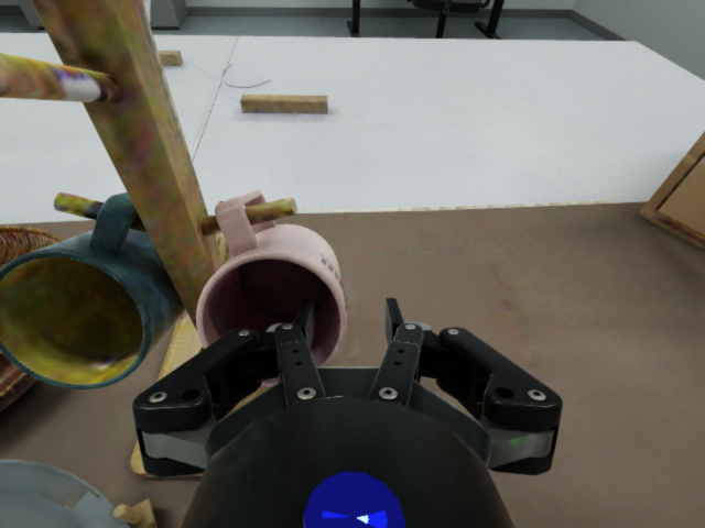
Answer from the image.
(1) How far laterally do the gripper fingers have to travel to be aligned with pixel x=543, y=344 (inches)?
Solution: 8.6 to the right
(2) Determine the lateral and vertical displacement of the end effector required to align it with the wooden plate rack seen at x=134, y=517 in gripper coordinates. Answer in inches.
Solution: 6.2 to the left and 6.5 down
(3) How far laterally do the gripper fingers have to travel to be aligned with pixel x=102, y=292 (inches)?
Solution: 7.2 to the left
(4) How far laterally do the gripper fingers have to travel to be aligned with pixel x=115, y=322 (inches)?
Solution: 6.6 to the left
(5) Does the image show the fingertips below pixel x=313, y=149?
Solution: Yes
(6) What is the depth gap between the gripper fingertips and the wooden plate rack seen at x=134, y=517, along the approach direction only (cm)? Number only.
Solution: 0.8
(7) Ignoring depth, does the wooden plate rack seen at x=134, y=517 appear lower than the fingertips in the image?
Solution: Yes
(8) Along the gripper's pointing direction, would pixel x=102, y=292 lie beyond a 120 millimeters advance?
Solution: No
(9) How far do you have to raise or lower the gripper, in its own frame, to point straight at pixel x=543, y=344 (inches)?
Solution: 4.6 down
